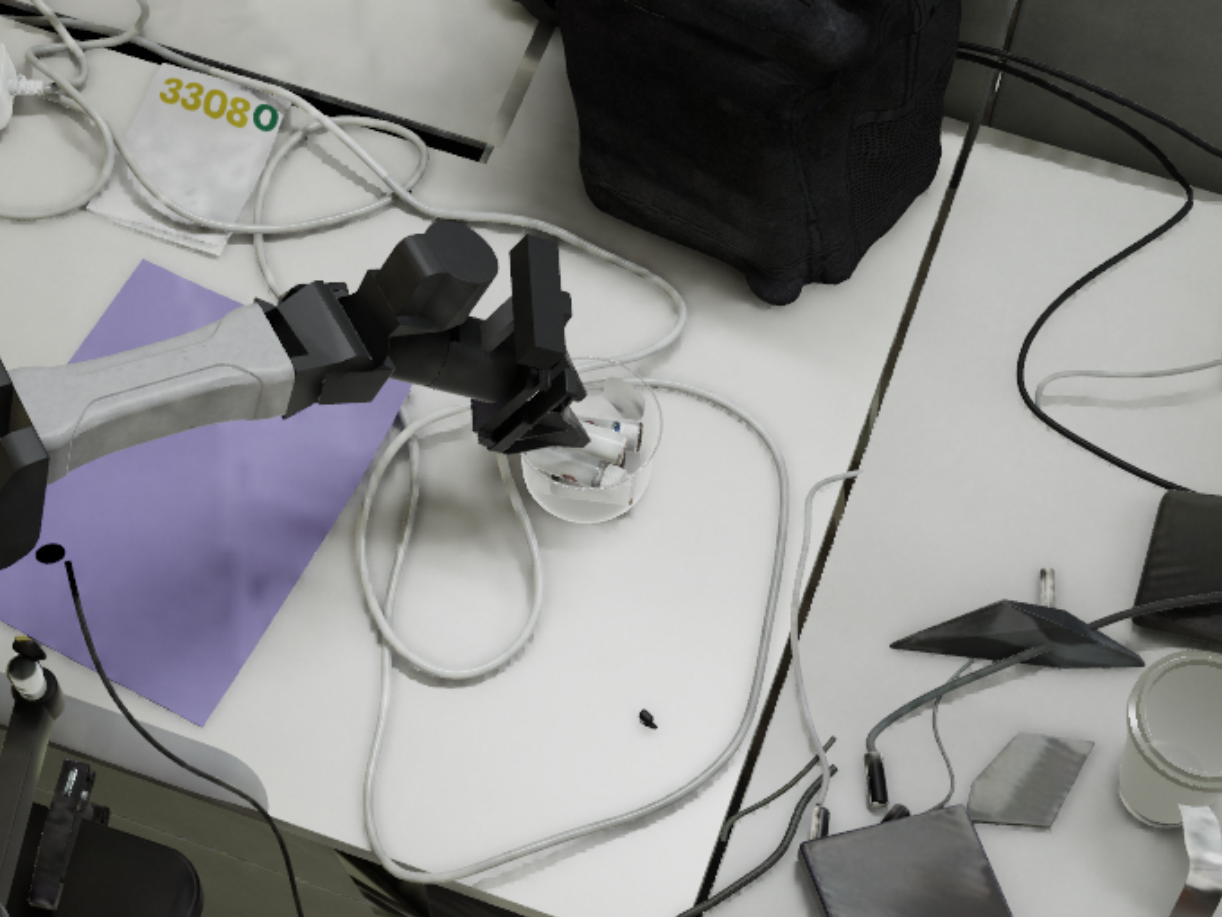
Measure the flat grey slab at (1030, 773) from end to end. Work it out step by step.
Real size ≈ 7.2 cm
Endpoints: (1023, 827), (1036, 733)
Size in the image = sqrt((1036 - 1023)^2 + (827 - 733)^2) = 95 px
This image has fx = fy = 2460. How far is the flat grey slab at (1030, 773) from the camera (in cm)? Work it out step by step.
Distance = focal length * real size / size in the image = 2460 * 7.2 / 95 = 186.4 cm
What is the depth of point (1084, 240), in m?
2.001
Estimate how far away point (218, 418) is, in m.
1.644
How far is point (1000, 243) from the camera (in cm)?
200.0
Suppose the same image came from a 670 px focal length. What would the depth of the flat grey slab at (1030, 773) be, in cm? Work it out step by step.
Distance = focal length * real size / size in the image = 670 * 7.2 / 95 = 50.8 cm
